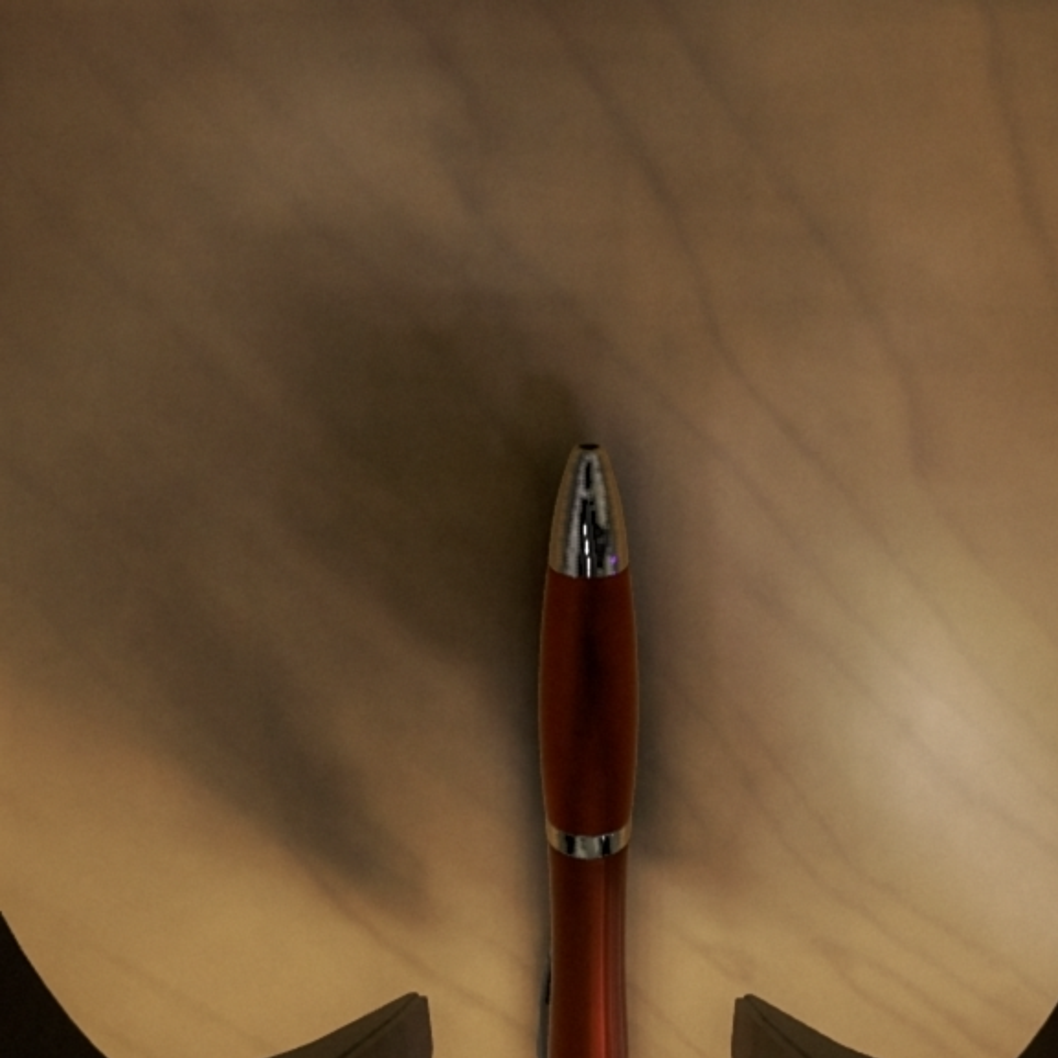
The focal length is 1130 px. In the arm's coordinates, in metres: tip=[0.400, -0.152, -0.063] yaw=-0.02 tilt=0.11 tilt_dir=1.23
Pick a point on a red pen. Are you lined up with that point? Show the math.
Red pen: pixel (574, 779)
Going straight down, the gripper lands at: (580, 977)
Error right in the picture ~ -0.001 m
Error up in the picture ~ 0.035 m
Picture right, in the arm's axes = (cos(yaw), sin(yaw)) = (cos(-0.02), sin(-0.02)) = (1.000, -0.020)
Picture up, in the arm's axes = (-sin(yaw), cos(yaw)) = (0.020, 1.000)
Move = error right * picture right + error up * picture up = -0.001 * (1.000, -0.020) + 0.035 * (0.020, 1.000) = (0.000, 0.035) m
Target = tip + move = (0.400, -0.152) + (0.000, 0.035) = (0.400, -0.117) m
Length of the move = sqrt(0.000**2 + 0.035**2) = 0.035 m
Lined up (within 0.02 m)? 0.035 >= 0.02, so no
